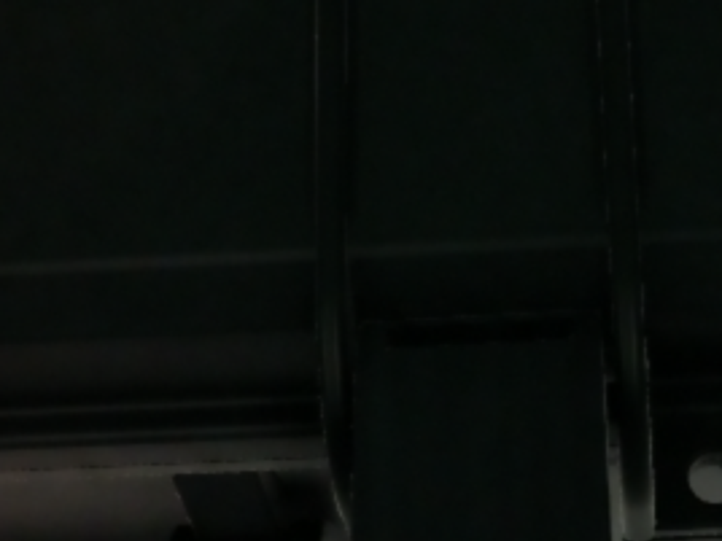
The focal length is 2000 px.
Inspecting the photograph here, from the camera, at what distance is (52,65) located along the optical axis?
21.5cm

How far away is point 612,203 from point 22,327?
6.2 cm

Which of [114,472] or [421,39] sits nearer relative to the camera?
[421,39]

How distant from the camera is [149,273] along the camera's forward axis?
0.206 metres

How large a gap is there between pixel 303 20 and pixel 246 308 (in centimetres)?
3.2

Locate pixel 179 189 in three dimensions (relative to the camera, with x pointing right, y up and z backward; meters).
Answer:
(-0.019, 0.008, -0.208)

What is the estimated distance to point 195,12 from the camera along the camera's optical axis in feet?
0.707

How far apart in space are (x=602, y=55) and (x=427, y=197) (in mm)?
23

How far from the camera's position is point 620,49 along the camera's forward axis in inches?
8.04

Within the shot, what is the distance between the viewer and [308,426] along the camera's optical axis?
0.718 ft

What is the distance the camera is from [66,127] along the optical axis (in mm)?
212

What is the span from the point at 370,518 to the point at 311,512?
0.090 metres

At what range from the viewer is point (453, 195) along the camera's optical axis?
203 millimetres

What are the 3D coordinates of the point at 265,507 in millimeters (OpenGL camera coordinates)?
(-12, -29, -249)

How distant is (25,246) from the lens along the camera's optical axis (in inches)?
8.18

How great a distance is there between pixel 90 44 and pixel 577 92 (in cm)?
5.2

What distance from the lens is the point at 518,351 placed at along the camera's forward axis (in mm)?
195

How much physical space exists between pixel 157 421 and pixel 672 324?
0.191 feet

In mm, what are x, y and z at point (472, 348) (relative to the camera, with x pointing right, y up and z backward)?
(11, -8, -197)
